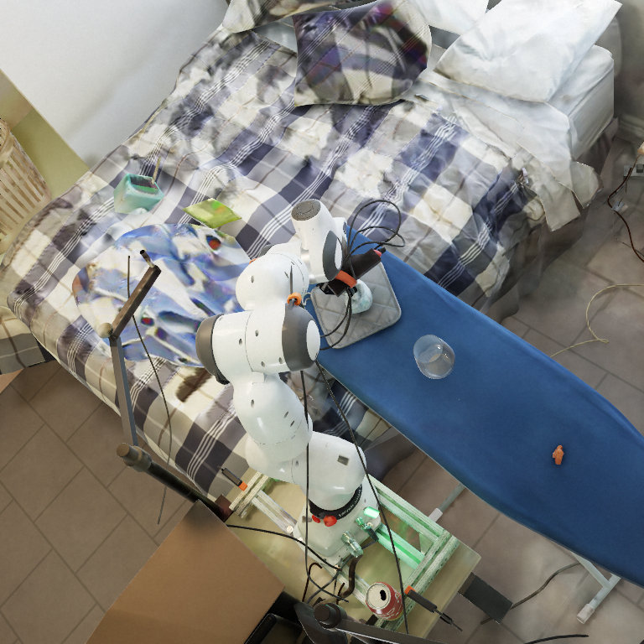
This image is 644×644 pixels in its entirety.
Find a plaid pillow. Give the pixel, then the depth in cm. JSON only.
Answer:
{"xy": [367, 56], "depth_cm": 253.6}

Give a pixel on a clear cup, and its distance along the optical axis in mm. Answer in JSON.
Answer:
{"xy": [440, 364], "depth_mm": 1753}

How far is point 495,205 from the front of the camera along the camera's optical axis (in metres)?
2.34

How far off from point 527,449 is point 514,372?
18.5 centimetres

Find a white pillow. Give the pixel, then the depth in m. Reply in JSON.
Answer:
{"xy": [528, 44], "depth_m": 2.335}

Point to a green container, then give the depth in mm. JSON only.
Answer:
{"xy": [142, 200], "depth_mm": 2615}

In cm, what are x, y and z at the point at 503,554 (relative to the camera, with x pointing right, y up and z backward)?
(58.5, -74.9, -245.4)

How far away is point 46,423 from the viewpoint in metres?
3.29

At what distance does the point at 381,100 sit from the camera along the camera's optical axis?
253.2 centimetres

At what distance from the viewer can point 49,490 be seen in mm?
3120

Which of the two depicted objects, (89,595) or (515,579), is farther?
(89,595)

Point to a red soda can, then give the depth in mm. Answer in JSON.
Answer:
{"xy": [387, 607], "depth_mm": 1564}

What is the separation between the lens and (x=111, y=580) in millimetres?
2842

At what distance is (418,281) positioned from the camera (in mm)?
1969

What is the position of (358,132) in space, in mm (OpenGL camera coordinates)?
(121, 633, -2538)

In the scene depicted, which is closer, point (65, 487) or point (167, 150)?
point (167, 150)

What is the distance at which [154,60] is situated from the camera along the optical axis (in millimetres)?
3239

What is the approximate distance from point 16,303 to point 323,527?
4.861 feet

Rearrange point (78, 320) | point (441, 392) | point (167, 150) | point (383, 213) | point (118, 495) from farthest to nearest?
1. point (118, 495)
2. point (167, 150)
3. point (78, 320)
4. point (383, 213)
5. point (441, 392)

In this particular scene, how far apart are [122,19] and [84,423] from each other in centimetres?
165.8

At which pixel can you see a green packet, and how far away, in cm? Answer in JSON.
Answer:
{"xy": [210, 207], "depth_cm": 244.2}

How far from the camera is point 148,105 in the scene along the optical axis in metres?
3.33

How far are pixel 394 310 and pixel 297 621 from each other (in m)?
0.78
